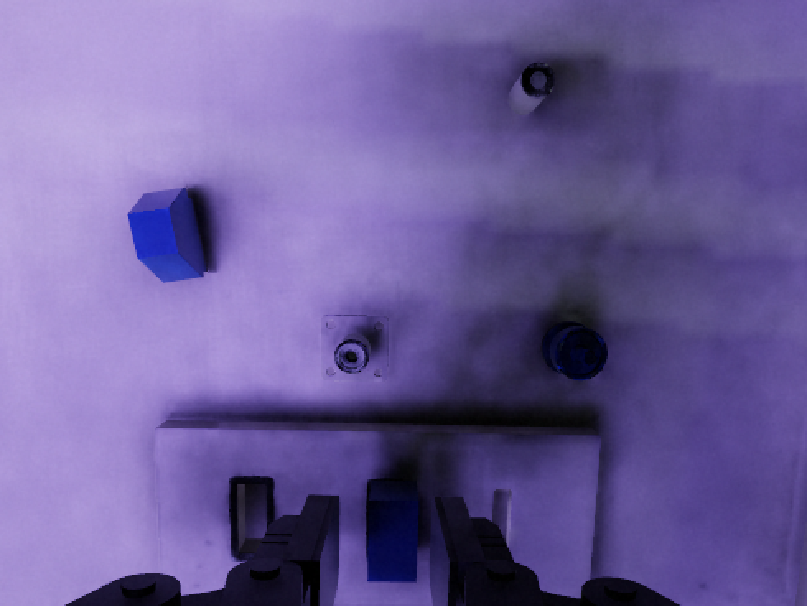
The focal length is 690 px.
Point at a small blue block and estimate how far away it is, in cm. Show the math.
Location: (168, 213)
Endpoints: (157, 191), (175, 281)
Apparent size = sqrt((175 - 157)^2 + (281 - 191)^2) = 92 px
Actual size ≈ 2.1 cm
Depth = focal length * actual size / apparent size = 690 * 2.1 / 92 = 15.8 cm
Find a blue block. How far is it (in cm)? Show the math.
Location: (386, 501)
Endpoints: (392, 480), (392, 582)
Apparent size = 582 - 480 = 102 px
Actual size ≈ 2.5 cm
Depth = focal length * actual size / apparent size = 690 * 2.5 / 102 = 16.9 cm
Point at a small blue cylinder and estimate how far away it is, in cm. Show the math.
Location: (565, 343)
Endpoints: (562, 373), (586, 327)
Apparent size = sqrt((586 - 562)^2 + (373 - 327)^2) = 52 px
Actual size ≈ 1.3 cm
Depth = focal length * actual size / apparent size = 690 * 1.3 / 52 = 17.2 cm
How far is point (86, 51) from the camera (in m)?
0.166
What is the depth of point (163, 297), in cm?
17.8
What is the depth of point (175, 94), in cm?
16.9
